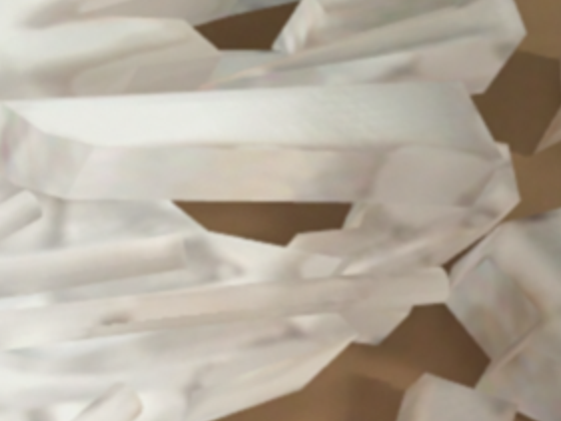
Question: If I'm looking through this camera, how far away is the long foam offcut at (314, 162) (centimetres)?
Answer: 23 cm

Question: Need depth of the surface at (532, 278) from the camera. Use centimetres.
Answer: 22 cm

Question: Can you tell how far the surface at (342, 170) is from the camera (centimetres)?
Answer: 23 cm

